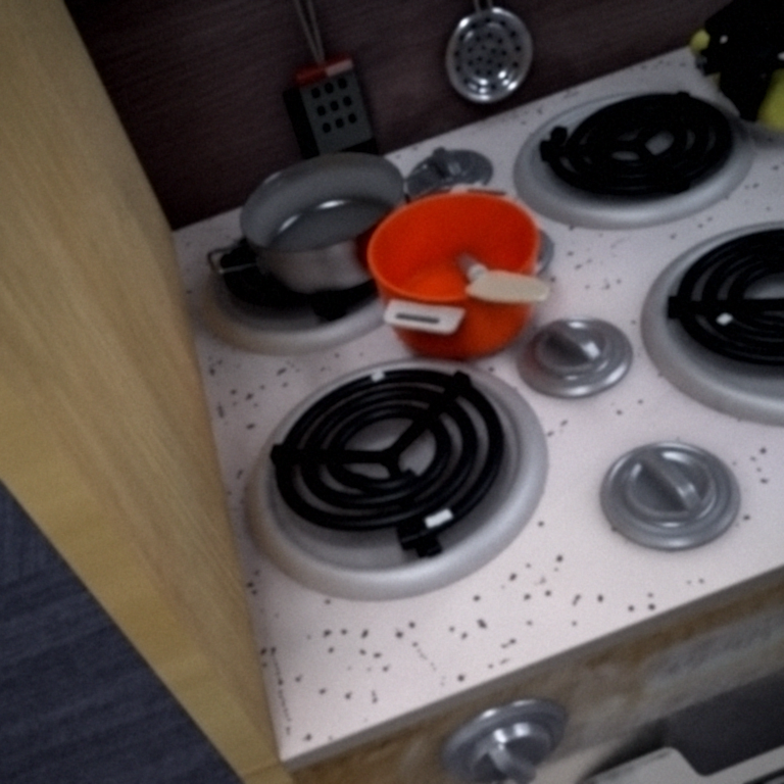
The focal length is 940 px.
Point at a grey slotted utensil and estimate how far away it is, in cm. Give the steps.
Pixel: (310, 104)
Opposite edges: (295, 82), (352, 64)
Span in pixels = √((352 - 295)² + (82 - 64)²) = 60 px
True span ≈ 3.7 cm
Depth = focal length · true span / span in pixels = 940 · 3.7 / 60 = 58.0 cm
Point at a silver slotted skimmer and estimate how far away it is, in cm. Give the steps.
Pixel: (480, 58)
Opposite edges: (464, 95), (513, 15)
Span in pixels = √((513 - 464)² + (95 - 15)²) = 94 px
True span ≈ 5.6 cm
Depth = focal length · true span / span in pixels = 940 · 5.6 / 94 = 56.0 cm
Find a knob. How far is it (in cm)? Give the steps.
Pixel: (668, 516)
Opposite edges: (599, 496), (740, 496)
Span in pixels = 740 - 599 = 141 px
True span ≈ 5.6 cm
Depth = focal length · true span / span in pixels = 940 · 5.6 / 141 = 37.3 cm
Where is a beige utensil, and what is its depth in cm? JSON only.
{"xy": [529, 291], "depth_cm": 38.5}
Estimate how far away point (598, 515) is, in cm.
39.2
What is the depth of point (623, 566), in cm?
37.3
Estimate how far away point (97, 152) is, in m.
0.446
